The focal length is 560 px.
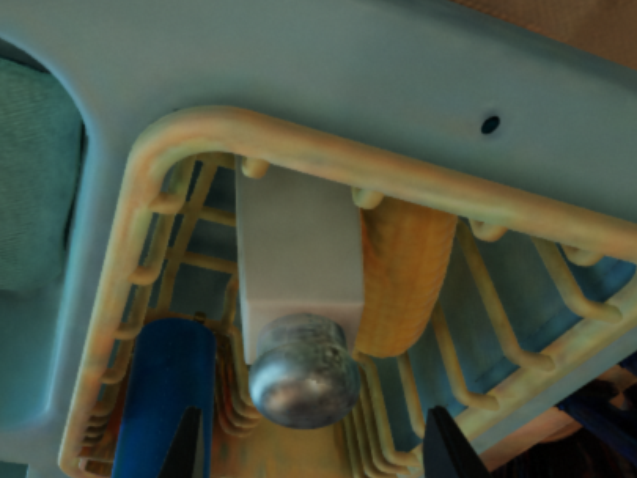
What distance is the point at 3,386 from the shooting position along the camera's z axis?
20.4 centimetres

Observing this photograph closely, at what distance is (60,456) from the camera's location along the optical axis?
19.5 centimetres

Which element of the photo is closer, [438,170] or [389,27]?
[389,27]

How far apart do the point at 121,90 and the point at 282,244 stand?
0.057 m

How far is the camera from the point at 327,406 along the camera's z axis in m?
0.123

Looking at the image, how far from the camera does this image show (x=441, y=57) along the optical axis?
0.324 feet

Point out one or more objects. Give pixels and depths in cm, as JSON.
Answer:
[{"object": "yellow dish rack", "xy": [326, 459], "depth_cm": 23.6}]

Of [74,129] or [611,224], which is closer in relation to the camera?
[611,224]

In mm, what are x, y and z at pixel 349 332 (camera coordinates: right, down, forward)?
(7, 22, 139)

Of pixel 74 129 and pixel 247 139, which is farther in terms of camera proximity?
pixel 74 129

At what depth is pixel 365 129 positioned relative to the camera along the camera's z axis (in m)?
0.109

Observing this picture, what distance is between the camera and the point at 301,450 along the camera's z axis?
0.233 meters

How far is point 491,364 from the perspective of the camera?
18.9 centimetres

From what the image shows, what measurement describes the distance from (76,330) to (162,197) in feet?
0.211

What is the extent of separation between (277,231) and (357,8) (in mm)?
65

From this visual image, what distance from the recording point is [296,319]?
5.11 inches

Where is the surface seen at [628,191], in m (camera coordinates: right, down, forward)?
(0.065, -0.011, 0.127)
